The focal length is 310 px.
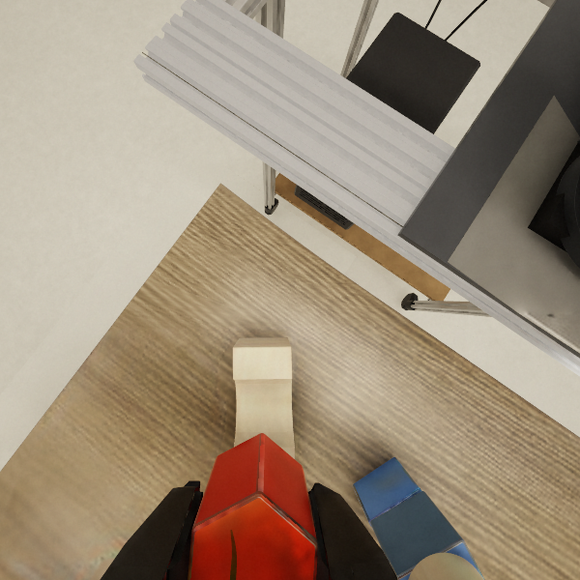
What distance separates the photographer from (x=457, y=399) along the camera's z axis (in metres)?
0.19

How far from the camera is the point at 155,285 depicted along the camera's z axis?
0.585 ft

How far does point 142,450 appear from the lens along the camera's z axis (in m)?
0.18

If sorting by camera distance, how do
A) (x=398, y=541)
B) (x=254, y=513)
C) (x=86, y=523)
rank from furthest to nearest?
1. (x=86, y=523)
2. (x=398, y=541)
3. (x=254, y=513)

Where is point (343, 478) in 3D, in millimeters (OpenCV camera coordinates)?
(28, 102, 185)

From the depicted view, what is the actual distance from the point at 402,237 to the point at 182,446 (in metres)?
0.17

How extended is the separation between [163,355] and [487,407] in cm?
18.8

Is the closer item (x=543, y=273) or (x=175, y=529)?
(x=175, y=529)

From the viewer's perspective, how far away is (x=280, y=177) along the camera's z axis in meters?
0.74

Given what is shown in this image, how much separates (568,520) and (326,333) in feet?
0.54

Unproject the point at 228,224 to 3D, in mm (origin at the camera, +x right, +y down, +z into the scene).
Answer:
(-39, -41, 182)

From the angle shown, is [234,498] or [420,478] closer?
[234,498]

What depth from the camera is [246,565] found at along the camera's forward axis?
9.5 cm

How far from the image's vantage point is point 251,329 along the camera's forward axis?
182 mm

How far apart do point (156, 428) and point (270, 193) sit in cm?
61.0

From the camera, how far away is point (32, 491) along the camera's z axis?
0.563 ft

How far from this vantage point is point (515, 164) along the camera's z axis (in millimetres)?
185
